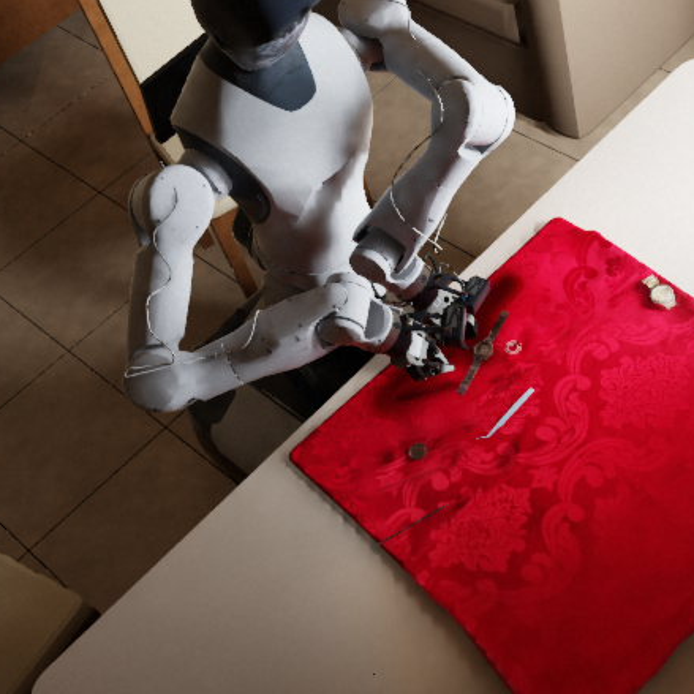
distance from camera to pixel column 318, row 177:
2.06 m
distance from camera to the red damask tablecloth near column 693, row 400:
2.12 m
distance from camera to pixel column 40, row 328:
3.77 m
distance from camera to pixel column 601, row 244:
2.37 m
